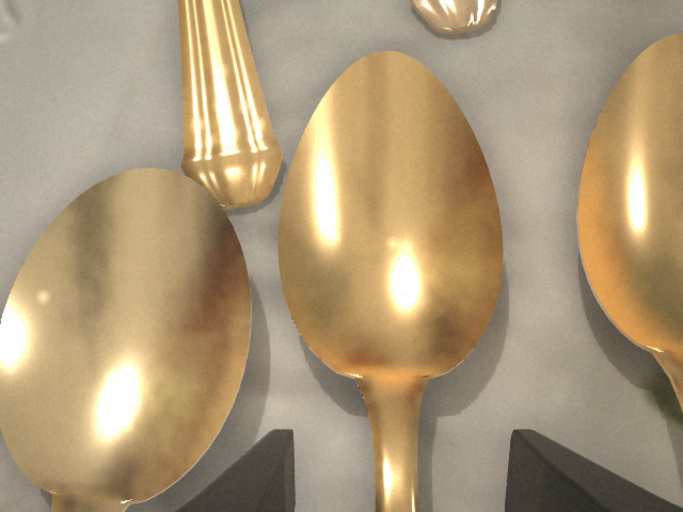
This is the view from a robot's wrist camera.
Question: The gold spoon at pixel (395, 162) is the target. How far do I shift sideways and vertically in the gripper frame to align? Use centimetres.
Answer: right 0.1 centimetres, then up 3.2 centimetres

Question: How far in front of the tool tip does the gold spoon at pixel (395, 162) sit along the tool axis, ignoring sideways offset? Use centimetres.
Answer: 4.0 centimetres

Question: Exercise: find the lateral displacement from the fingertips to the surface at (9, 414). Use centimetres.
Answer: left 5.6 centimetres

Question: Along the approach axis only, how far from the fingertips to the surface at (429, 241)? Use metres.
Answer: 0.032 metres

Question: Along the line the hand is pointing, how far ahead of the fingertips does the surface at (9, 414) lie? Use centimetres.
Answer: 1.0 centimetres

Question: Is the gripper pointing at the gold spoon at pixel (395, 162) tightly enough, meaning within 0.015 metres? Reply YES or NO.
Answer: NO

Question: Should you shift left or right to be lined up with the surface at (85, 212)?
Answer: left

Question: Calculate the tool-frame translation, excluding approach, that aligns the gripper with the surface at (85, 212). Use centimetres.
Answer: left 4.8 centimetres, then up 2.6 centimetres

